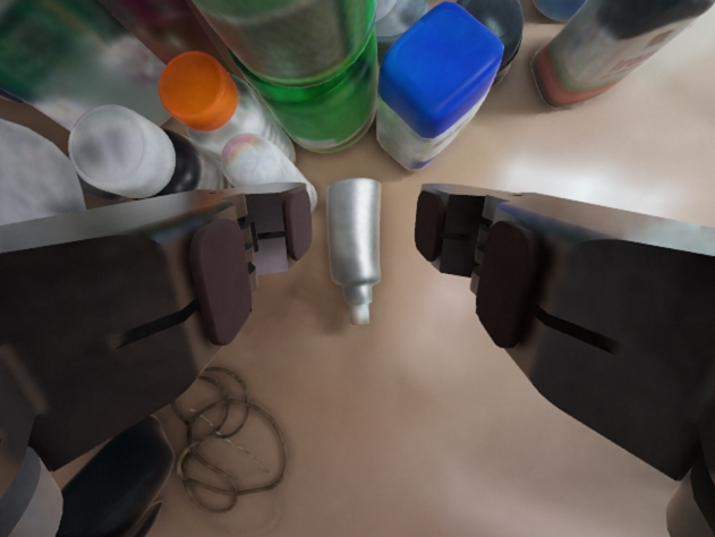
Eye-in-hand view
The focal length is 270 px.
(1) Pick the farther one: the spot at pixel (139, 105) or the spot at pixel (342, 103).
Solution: spot at pixel (139, 105)
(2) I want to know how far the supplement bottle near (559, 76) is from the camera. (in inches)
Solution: 8.3
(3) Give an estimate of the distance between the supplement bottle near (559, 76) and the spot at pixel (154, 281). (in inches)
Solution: 11.6
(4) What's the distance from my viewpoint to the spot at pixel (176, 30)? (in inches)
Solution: 7.3
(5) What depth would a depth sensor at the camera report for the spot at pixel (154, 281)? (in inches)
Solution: 1.9
